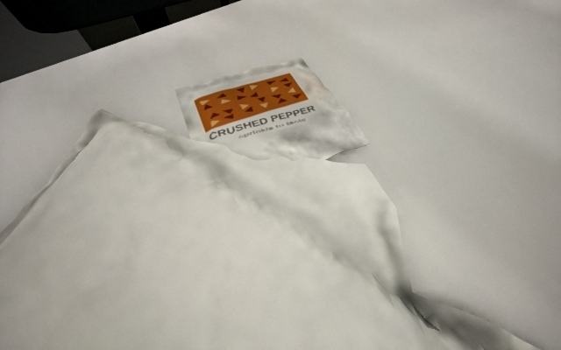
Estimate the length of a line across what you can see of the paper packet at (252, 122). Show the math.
Physical size ≈ 6.0 cm
Edge pixels: (190, 138), (337, 102)
Size in pixels = √((337 - 190)² + (138 - 102)²) = 151 px
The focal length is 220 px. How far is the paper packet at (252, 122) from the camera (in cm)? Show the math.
Depth = focal length · physical size / size in pixels = 220 · 6.0 / 151 = 8.7 cm
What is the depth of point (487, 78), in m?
0.103
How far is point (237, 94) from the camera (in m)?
0.089
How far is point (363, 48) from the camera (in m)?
0.113
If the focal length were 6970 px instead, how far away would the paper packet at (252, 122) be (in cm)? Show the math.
Depth = focal length · physical size / size in pixels = 6970 · 6.0 / 151 = 277.0 cm
